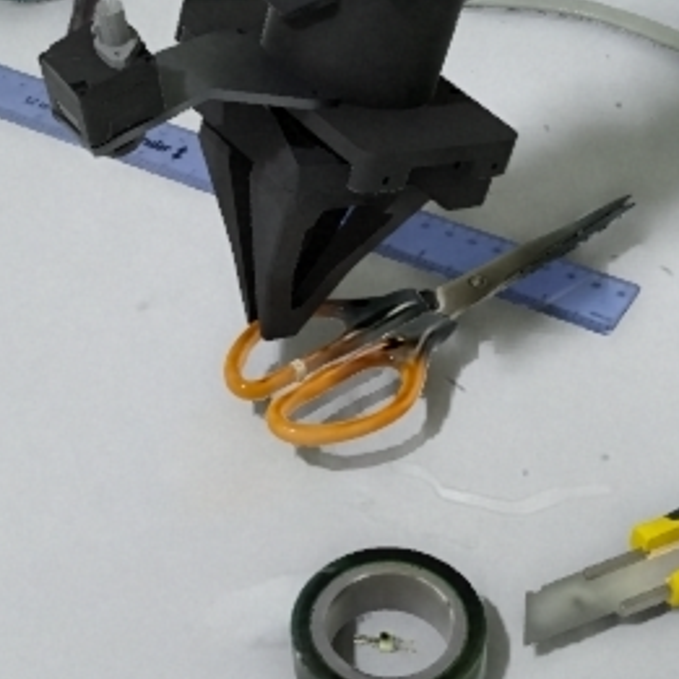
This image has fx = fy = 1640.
(1) What's the range from the camera to the spot at (61, 71)?
(A) 17.7 inches
(B) 10.3 inches
Solution: A
(2) Between the spot at (318, 355) and the spot at (623, 516), how far is it?
(A) 2.9 inches
(B) 1.2 inches
(C) 4.5 inches
(D) 1.8 inches
Solution: C
(3) How far away does the spot at (630, 186) sit from the point where this was shot?
(A) 25.8 inches
(B) 17.3 inches
(C) 11.6 inches
Solution: A
